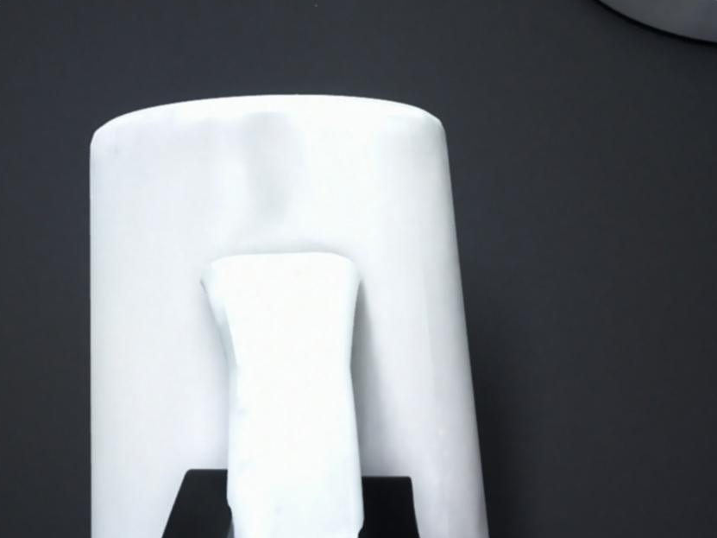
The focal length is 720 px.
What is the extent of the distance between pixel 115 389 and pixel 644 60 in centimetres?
24.8

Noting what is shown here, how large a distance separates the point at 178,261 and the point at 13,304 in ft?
0.481

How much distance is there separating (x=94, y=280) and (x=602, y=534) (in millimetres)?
158

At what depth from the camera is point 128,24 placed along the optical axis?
0.944 feet

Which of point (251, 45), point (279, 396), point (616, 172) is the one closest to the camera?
point (279, 396)

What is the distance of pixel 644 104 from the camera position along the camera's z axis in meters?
0.276

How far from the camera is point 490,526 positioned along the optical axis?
0.204 meters

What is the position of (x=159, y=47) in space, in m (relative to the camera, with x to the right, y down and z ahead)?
(-0.079, -0.087, 0.283)

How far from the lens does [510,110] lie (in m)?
0.273

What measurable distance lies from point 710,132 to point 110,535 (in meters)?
0.248

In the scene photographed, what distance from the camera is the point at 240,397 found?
0.299ft

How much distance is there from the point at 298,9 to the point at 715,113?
166 millimetres

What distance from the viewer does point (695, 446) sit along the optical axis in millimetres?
217

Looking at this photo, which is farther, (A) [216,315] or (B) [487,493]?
(B) [487,493]

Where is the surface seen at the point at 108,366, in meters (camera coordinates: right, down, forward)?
(-0.043, 0.017, 0.121)

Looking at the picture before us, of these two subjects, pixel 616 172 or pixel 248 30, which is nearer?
pixel 616 172

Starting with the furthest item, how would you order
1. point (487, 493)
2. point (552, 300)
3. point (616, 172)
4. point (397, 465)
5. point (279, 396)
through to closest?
point (616, 172) > point (552, 300) > point (487, 493) > point (397, 465) > point (279, 396)

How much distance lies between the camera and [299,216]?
0.364 ft

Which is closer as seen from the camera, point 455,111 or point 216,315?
point 216,315

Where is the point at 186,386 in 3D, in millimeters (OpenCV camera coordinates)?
(-27, 18, 111)

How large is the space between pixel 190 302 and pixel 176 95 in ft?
0.594

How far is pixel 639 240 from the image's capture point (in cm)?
24.9

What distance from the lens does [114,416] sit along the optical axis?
119 mm
